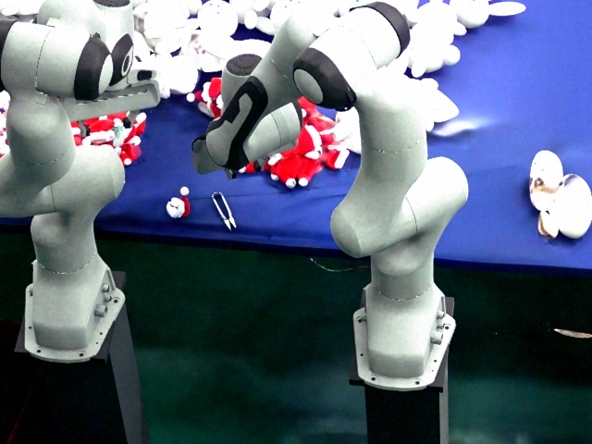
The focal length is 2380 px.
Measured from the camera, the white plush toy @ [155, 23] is 4.8m away.
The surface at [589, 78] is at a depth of 4.7m.
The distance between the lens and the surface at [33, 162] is 4.0m.
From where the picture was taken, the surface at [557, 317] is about 5.2m away.
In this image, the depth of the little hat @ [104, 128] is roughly 4.6m.
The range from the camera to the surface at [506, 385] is 5.1m.
